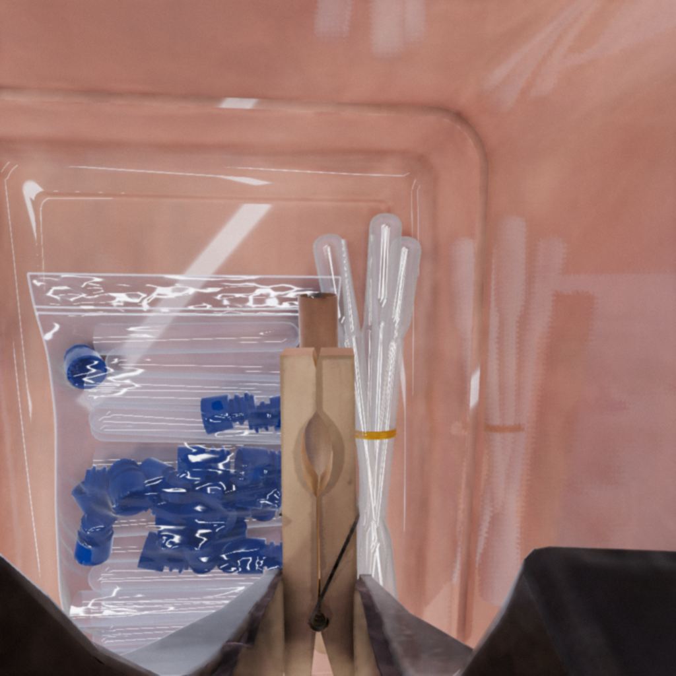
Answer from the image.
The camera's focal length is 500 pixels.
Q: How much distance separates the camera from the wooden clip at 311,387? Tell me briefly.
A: Around 4.3 inches.
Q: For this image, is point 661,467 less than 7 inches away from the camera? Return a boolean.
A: True
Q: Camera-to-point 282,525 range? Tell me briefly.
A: 4.5 inches or so.
